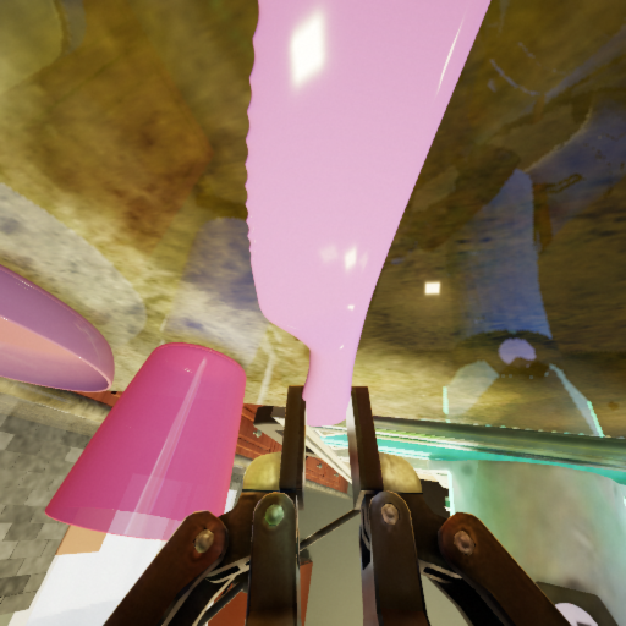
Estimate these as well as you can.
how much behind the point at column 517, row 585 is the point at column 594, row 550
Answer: 16.5 cm
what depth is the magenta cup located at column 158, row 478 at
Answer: 12.2 cm
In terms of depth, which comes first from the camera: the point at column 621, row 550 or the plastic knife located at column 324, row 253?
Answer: the plastic knife located at column 324, row 253
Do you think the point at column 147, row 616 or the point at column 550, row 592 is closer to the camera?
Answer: the point at column 147, row 616
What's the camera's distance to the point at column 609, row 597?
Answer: 22.3 cm
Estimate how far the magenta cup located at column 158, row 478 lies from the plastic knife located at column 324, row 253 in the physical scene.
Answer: 12.7 cm
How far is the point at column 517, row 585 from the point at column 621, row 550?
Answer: 29.8 cm
